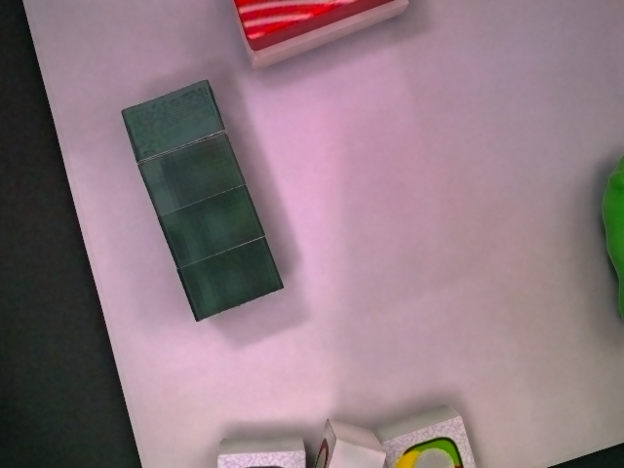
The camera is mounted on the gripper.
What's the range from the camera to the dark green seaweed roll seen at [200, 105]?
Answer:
255 millimetres, roughly.
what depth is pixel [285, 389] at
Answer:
Roughly 292 millimetres.
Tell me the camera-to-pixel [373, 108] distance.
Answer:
Pixel [373, 108] sits about 298 millimetres away.
